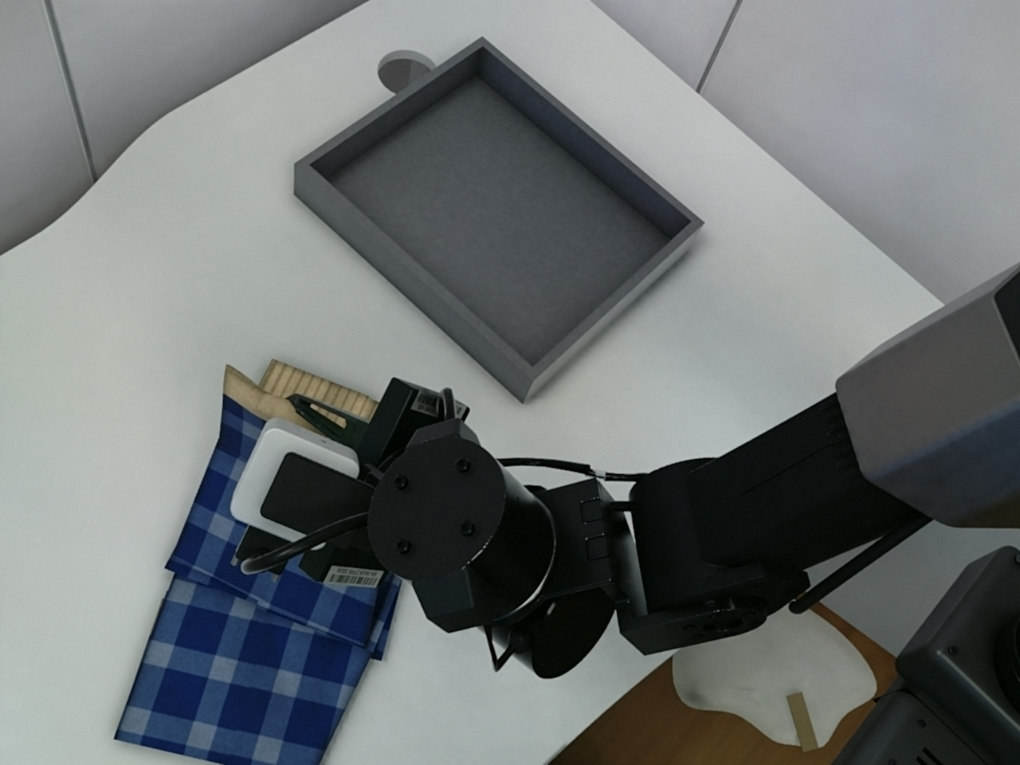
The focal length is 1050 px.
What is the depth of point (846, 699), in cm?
144.6
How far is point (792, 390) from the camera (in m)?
0.83
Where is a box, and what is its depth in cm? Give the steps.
Position in the image: (568, 234)
Opposite edges: (383, 102), (616, 316)
Apparent span = sqrt((616 - 383)^2 + (316 - 102)^2) = 316 px
True span: about 25.2 cm
Depth = focal length * true span / apparent span = 1050 * 25.2 / 316 = 83.7 cm
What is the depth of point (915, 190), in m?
0.92
